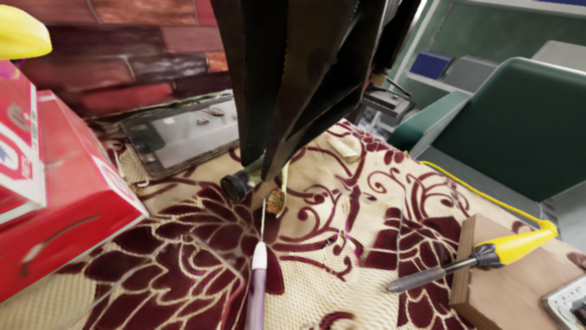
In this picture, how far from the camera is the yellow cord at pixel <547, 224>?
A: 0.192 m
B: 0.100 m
A: 0.192 m
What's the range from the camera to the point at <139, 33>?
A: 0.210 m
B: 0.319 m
A: 0.210 m
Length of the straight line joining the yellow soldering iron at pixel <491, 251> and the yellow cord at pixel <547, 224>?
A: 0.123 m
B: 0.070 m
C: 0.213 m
A: 0.123 m
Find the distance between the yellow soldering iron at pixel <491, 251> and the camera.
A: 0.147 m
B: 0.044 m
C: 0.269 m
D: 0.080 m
A: 0.147 m
